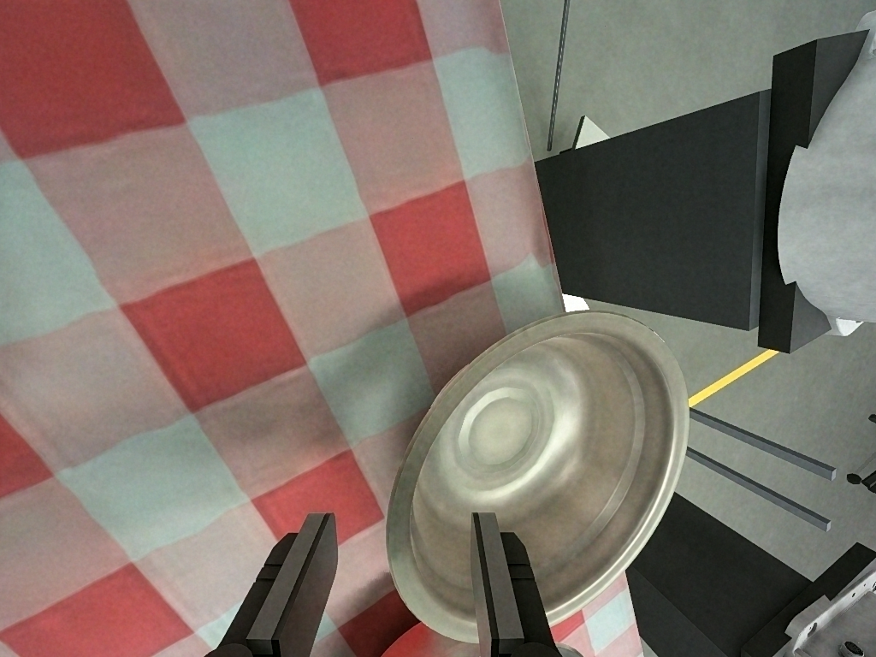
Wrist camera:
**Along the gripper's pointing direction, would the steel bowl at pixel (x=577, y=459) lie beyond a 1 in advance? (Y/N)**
Y.

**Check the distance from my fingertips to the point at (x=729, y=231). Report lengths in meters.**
0.262

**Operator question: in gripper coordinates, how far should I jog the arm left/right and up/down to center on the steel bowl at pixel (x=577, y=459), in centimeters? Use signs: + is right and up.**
(8.2, -2.1)

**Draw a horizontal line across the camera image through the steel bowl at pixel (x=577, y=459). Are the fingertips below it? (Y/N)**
Y.

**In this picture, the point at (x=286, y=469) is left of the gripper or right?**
left

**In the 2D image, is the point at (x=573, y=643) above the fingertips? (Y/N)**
N.

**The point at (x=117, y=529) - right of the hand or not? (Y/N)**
N.

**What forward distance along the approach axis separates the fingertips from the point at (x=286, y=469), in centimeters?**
3.4

